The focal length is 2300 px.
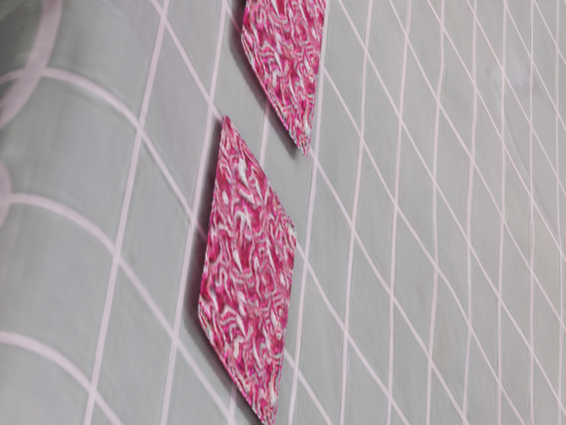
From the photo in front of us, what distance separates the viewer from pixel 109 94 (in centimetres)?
64.8

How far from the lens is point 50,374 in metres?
0.578

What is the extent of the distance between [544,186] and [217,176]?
428 millimetres

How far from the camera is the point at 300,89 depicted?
0.787 metres

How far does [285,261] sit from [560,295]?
0.364 meters

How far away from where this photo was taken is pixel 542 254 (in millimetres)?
1066

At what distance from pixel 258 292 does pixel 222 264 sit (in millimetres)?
27

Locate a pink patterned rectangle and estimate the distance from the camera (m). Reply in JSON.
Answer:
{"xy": [272, 56], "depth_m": 0.768}

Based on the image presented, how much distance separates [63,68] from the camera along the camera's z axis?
643 millimetres

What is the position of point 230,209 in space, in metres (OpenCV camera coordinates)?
(-0.016, -0.001, 0.703)

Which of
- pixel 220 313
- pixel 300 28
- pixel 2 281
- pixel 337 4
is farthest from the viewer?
pixel 337 4

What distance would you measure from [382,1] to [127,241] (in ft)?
1.014

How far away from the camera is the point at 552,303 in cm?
105.9

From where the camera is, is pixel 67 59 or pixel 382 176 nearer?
pixel 67 59

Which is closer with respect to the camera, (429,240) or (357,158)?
(357,158)

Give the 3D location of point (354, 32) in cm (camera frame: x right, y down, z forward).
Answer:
(2.7, -6.9, 87.7)

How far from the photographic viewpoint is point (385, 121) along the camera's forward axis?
0.891 m

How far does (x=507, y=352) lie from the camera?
97.6 centimetres
